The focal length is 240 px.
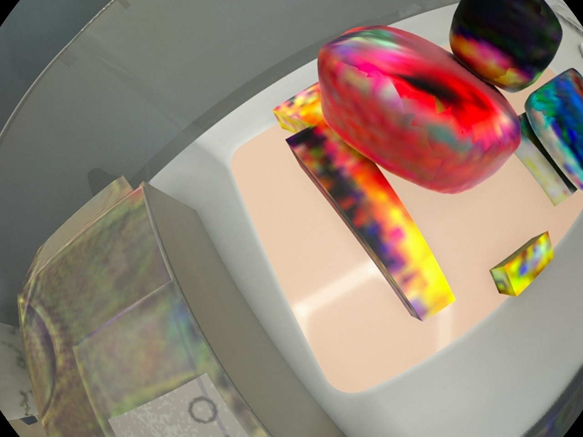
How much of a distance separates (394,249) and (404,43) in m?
0.084

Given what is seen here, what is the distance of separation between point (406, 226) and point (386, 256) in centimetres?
1.3

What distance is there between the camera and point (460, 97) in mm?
49

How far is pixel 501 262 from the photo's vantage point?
0.079m

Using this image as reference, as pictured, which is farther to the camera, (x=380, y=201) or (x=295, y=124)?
(x=295, y=124)

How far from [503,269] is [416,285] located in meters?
0.044

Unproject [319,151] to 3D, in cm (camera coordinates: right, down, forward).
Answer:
(1.2, -2.8, 9.7)

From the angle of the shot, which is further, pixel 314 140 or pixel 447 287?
pixel 314 140

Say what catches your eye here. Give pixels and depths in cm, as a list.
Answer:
- yellow block [508,276]: 6.7 cm

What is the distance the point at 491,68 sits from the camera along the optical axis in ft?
0.220

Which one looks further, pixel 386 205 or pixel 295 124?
pixel 295 124

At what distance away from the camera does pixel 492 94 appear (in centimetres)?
7.0

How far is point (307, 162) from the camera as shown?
97 mm

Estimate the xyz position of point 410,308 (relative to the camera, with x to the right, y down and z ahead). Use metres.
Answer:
(0.045, 0.034, 0.078)

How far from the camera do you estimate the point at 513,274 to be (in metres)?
0.066

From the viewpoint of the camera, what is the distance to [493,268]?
78mm

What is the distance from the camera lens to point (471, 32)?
0.063 m

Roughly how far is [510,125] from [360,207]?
68 millimetres
